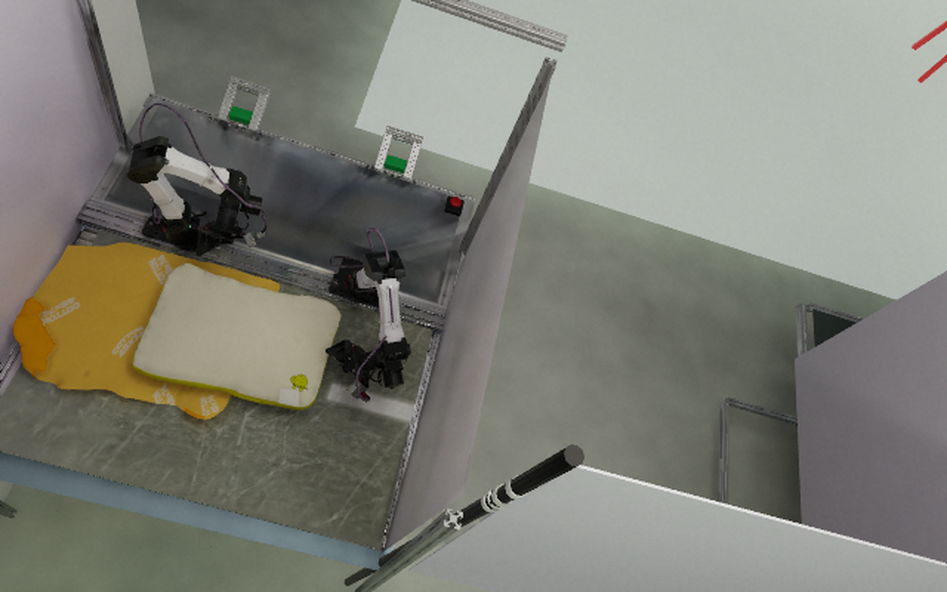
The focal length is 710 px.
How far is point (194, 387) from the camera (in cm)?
206.9
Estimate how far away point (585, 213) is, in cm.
371.7
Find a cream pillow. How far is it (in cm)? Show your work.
Pixel: (196, 350)
Endpoints: (150, 315), (326, 362)
Span in the image = sqrt((326 - 150)^2 + (362 - 315)^2) = 182 px
True span: about 52.5 cm
Distance from the camera = focal length * true span / span in the image = 710 * 52.5 / 182 = 204.8 cm
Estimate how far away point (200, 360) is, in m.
2.024
